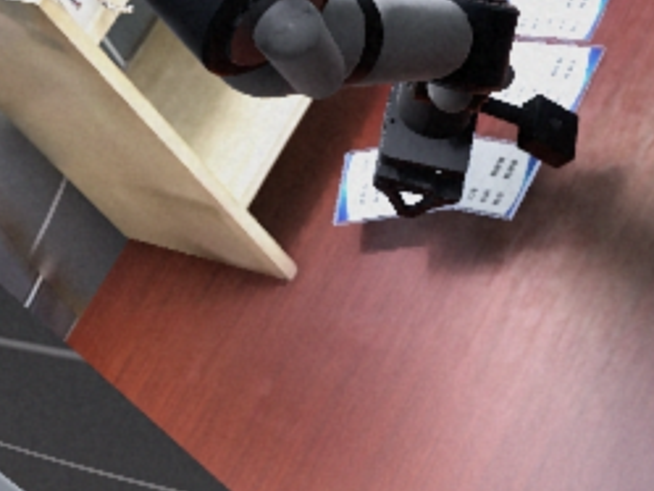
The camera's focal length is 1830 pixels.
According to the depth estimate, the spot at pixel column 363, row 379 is 1.42 m from the camera.
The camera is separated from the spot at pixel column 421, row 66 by 1.11 m.
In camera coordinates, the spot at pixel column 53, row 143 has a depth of 1.50 m.
